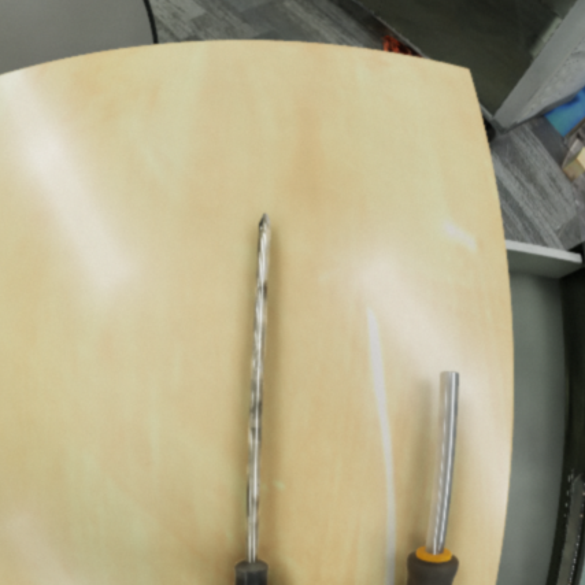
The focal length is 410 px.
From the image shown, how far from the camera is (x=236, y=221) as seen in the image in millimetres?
179

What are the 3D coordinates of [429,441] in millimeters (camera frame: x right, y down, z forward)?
(59, 62, 158)

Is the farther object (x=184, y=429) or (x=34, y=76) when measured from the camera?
(x=34, y=76)

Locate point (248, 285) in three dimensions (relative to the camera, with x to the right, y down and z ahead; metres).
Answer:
(-0.019, -0.003, 0.171)

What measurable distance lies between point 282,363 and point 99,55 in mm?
218

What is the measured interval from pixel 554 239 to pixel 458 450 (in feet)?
4.36

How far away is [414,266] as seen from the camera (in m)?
0.18

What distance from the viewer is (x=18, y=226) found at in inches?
6.86

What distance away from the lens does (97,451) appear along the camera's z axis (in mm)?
150

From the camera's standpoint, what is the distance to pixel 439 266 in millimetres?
179

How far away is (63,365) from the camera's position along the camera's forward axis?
158 mm

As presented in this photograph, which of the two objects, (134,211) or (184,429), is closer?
(184,429)

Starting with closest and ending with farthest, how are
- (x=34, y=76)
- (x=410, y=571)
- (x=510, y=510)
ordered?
(x=410, y=571), (x=34, y=76), (x=510, y=510)

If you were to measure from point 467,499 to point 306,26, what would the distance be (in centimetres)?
163.8

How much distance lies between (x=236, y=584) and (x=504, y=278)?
0.18 metres

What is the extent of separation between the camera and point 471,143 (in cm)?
19.9

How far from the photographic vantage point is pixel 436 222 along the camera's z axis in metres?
0.18
